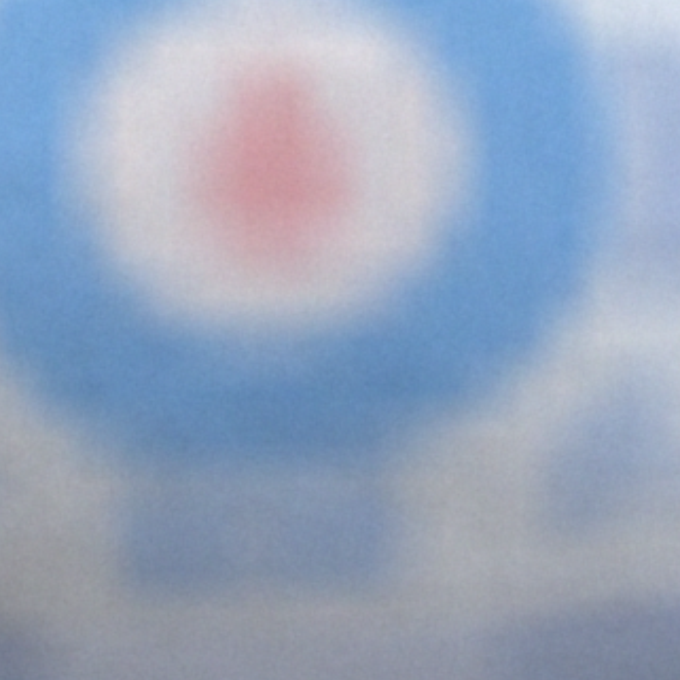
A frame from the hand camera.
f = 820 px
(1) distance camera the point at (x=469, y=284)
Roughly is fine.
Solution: About 6 centimetres.
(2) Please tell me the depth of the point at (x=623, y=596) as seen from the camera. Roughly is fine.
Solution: About 6 centimetres.
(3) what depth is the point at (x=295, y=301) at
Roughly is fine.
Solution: About 6 centimetres.
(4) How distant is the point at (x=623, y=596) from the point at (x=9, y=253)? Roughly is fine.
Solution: About 6 centimetres.
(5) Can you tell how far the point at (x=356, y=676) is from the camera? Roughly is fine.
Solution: About 6 centimetres.
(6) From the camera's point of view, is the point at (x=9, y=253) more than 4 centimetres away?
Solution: Yes.
